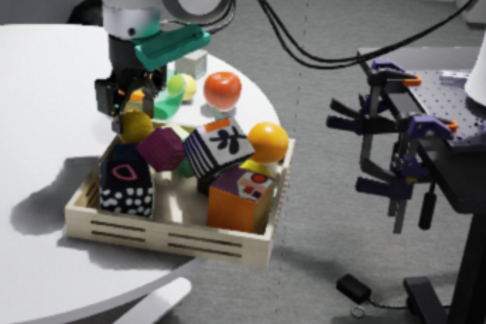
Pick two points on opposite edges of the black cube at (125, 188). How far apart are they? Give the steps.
Actual size: about 7.7 cm
Edge pixels: (99, 188), (153, 188)
Apparent size = 153 - 99 = 54 px
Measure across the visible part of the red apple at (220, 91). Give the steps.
Actual size: about 7.3 cm
Edge pixels: (203, 91), (241, 91)
Apparent size = 241 - 203 = 38 px
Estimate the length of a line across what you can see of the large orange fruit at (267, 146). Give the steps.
Actual size: about 7.0 cm
Edge pixels: (267, 122), (267, 164)
Apparent size = 164 - 122 = 42 px
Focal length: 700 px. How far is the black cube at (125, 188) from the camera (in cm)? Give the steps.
Distance from the camera = focal length * actual size / apparent size = 700 * 7.7 / 54 = 99.8 cm
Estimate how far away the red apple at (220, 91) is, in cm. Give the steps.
Distance from the camera = focal length * actual size / apparent size = 700 * 7.3 / 38 = 134.5 cm
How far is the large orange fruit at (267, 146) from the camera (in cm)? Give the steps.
Distance from the camera = focal length * actual size / apparent size = 700 * 7.0 / 42 = 116.7 cm
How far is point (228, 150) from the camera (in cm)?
108.2
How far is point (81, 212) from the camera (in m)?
1.007
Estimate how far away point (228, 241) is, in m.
0.988
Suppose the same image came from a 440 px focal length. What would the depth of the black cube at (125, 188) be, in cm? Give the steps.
Distance from the camera = focal length * actual size / apparent size = 440 * 7.7 / 54 = 62.7 cm
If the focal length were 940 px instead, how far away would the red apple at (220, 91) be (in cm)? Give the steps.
Distance from the camera = focal length * actual size / apparent size = 940 * 7.3 / 38 = 180.6 cm
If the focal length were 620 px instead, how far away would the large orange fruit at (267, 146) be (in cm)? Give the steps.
Distance from the camera = focal length * actual size / apparent size = 620 * 7.0 / 42 = 103.3 cm
